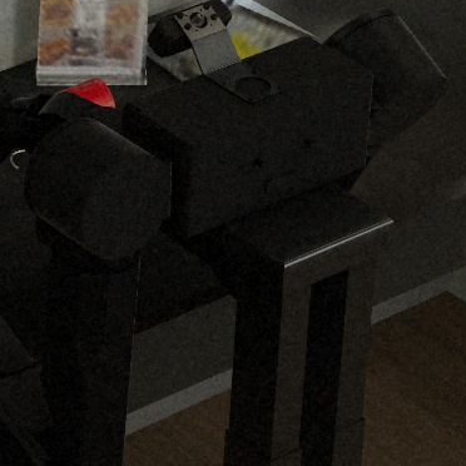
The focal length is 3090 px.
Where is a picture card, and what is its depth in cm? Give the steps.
Position in the image: (74, 35)
Endpoints: (40, 12), (147, 15)
Span in the image = √((147 − 40)² + (15 − 12)²) = 107 px
Real span ≈ 14.8 cm
Depth = focal length × real span / span in the image = 3090 × 14.8 / 107 = 427.4 cm
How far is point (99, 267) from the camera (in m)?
3.25
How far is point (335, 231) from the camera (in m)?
3.29
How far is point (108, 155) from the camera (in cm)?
320.2
